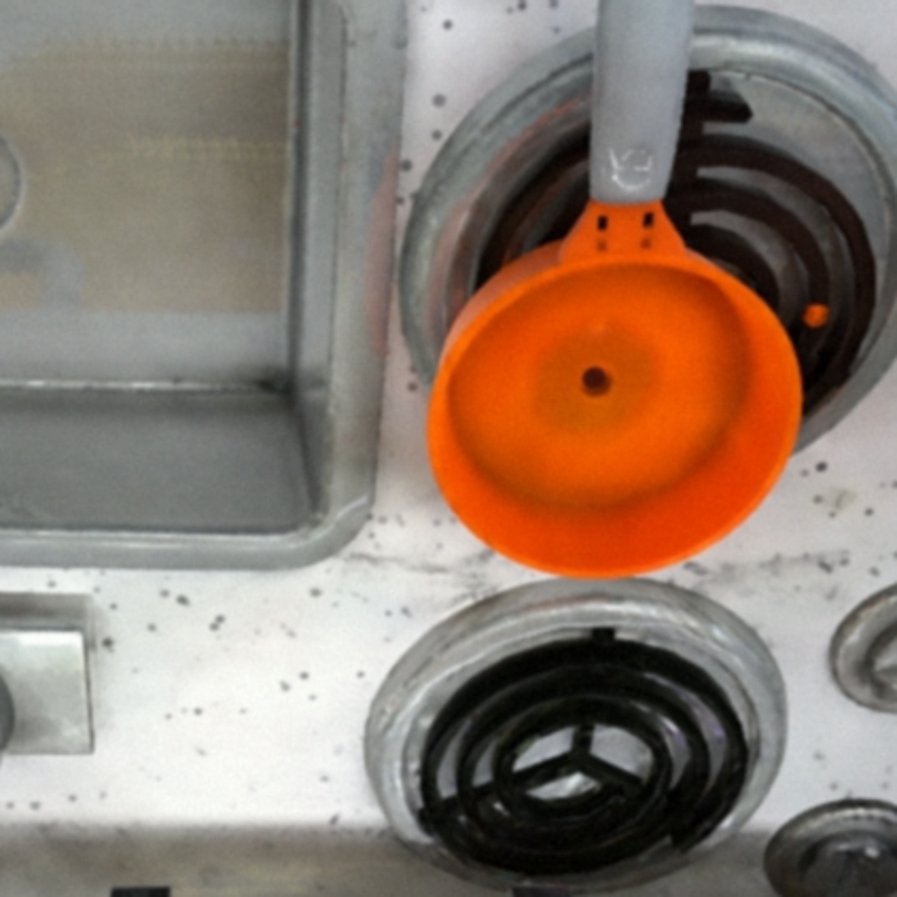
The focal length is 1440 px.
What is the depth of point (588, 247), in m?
0.321
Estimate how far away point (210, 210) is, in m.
0.435
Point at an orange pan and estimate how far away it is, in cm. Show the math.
Location: (652, 387)
Endpoints: (536, 250), (799, 368)
Apparent size = sqrt((799 - 536)^2 + (368 - 250)^2) = 288 px
Physical size: about 6.7 cm
Distance from the camera = focal length * physical size / apparent size = 1440 * 6.7 / 288 = 33.5 cm
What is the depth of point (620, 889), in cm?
49.5
